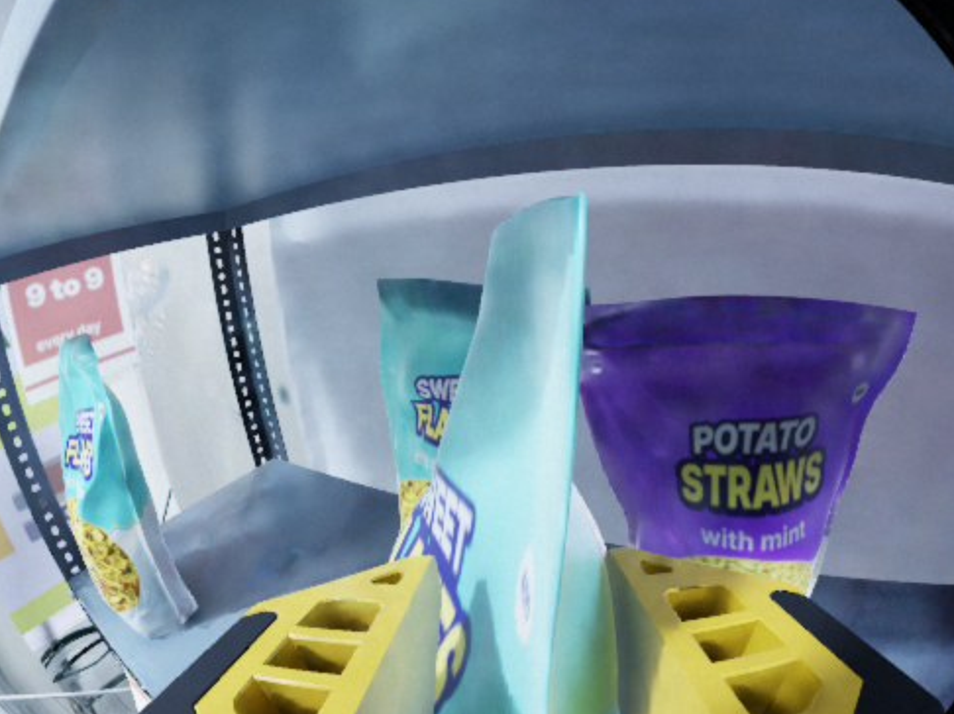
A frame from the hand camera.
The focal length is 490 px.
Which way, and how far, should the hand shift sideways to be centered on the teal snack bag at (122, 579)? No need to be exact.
Left by 0.34 metres.
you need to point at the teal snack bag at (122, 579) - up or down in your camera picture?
Down.
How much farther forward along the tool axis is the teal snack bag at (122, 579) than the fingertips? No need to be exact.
0.15 metres.
